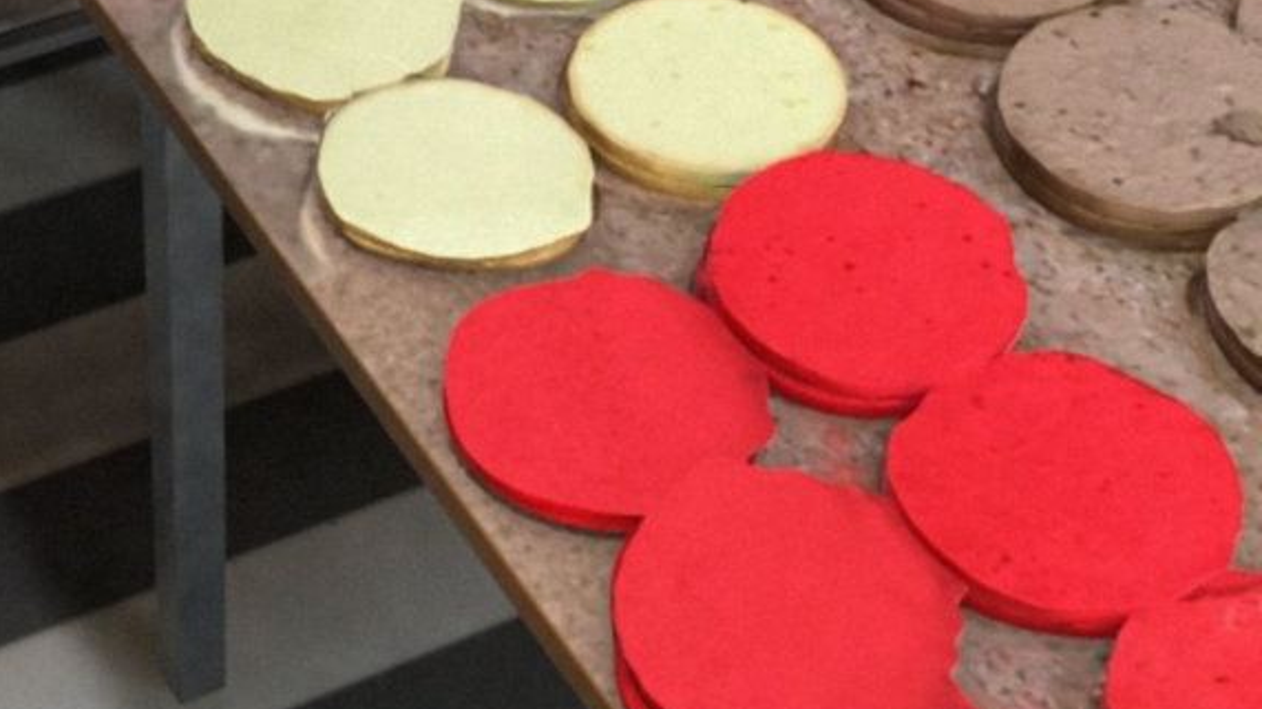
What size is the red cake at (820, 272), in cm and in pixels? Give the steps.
Physical span ≈ 15.6 cm
Opposite edges: (709, 236), (1018, 338)
Apparent span = √((1018 - 709)² + (338 - 236)²) = 325 px
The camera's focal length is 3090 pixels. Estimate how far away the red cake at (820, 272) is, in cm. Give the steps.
Depth = focal length × physical span / apparent span = 3090 × 15.6 / 325 = 148.3 cm
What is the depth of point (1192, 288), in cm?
153.8
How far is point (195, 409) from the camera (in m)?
2.118
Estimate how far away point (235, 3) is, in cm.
164.8
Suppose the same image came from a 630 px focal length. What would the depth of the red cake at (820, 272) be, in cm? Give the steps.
Depth = focal length × physical span / apparent span = 630 × 15.6 / 325 = 30.2 cm
